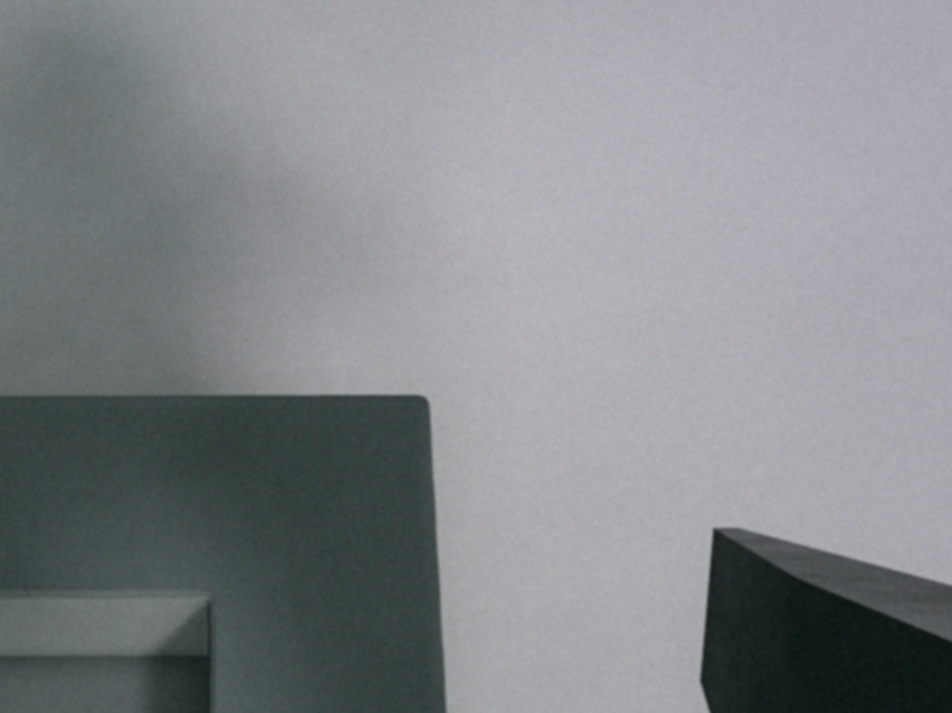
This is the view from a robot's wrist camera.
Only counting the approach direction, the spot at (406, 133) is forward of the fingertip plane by 170 mm.
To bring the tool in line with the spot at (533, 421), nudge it right.
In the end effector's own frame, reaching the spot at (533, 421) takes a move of 40 mm to the right, 27 mm down and 135 mm forward.
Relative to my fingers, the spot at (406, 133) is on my right.
